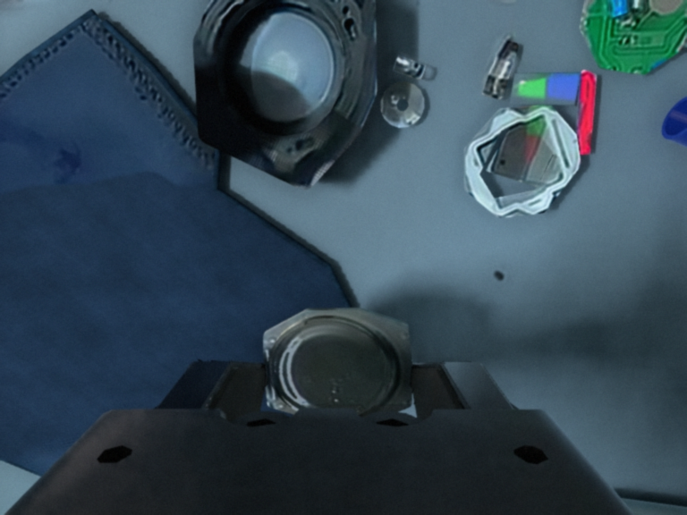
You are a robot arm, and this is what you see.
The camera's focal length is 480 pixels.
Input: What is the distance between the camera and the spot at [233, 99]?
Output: Estimated at 117 mm.
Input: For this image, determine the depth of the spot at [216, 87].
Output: It's 109 mm away.
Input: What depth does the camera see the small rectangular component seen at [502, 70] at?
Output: It's roughly 116 mm from the lens.
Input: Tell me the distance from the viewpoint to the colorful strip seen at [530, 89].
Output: The camera is 118 mm from the colorful strip seen at [530, 89].
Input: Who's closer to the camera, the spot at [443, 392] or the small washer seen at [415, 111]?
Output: It looks like the spot at [443, 392] is nearer.
